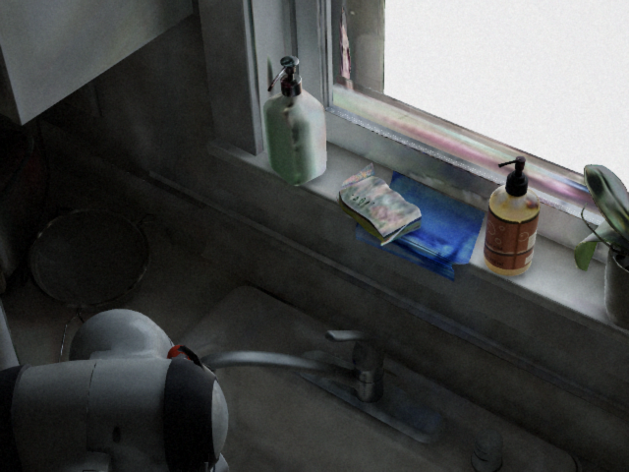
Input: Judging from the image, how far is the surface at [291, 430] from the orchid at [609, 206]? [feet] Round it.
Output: Approximately 2ft
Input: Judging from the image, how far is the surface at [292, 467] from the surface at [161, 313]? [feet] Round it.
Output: Approximately 1ft
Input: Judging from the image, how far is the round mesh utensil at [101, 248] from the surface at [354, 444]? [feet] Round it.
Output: Approximately 2ft
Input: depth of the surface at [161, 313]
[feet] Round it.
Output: Approximately 6ft
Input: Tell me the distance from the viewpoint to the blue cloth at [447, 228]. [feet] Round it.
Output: Approximately 5ft
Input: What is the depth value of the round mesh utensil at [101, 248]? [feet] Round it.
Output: Approximately 6ft
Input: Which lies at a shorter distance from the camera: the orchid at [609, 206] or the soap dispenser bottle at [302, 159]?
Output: The orchid
